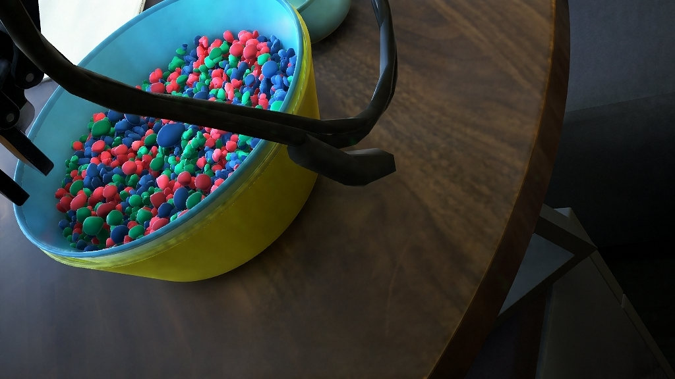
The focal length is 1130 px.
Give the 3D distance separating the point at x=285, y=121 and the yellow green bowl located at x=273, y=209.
21.9 cm.
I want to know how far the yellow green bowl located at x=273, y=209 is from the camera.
54.3 cm.
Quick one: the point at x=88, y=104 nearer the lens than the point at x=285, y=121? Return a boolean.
False
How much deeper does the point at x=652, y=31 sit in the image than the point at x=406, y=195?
89.8 cm.
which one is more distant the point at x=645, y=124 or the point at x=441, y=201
The point at x=645, y=124.
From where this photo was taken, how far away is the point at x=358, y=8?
65.7 cm.
